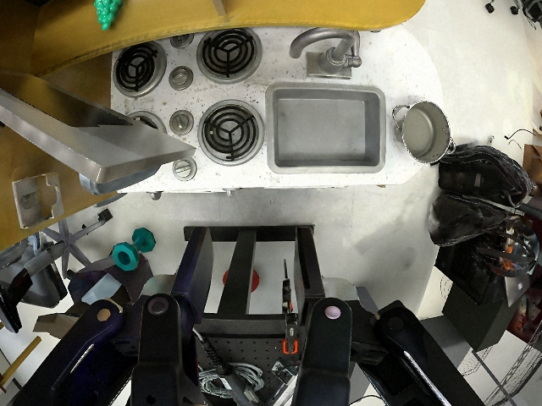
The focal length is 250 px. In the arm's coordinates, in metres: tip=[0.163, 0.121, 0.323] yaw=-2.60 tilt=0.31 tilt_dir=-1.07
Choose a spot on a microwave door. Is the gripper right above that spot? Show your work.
Microwave door: pixel (72, 128)
Spot straight below the gripper: (264, 161)
Offset right in the picture ≈ -0.111 m
Offset up in the picture ≈ 0.062 m
Picture right, in the arm's axes = (cos(yaw), sin(yaw)) = (cos(-2.60), sin(-2.60)) = (-0.857, -0.516)
Picture up, in the arm's axes = (-sin(yaw), cos(yaw)) = (0.516, -0.857)
Move = offset right · picture right + offset up · picture up = -0.111 · (-0.857, -0.516) + 0.062 · (0.516, -0.857) = (0.127, 0.004) m
New position = tip + move = (0.163, 0.121) + (0.127, 0.004) = (0.290, 0.125) m
Length of the move = √(0.127² + 0.004²) = 0.127 m
Lined up (within 0.02 m)? 0.127 ≥ 0.02, so no
